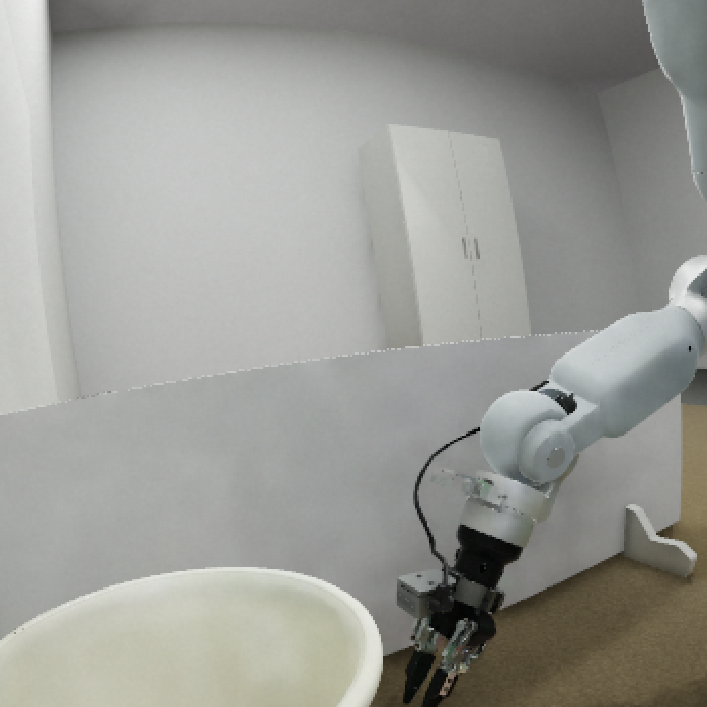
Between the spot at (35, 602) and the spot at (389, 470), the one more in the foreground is the spot at (35, 602).
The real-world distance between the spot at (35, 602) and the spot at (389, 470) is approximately 43.8 cm.
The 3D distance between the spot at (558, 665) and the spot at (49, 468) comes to 64.6 cm.
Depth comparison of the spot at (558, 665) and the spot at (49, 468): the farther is the spot at (558, 665).
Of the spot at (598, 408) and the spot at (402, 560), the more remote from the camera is the spot at (402, 560).
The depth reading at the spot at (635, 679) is 49.8 cm.
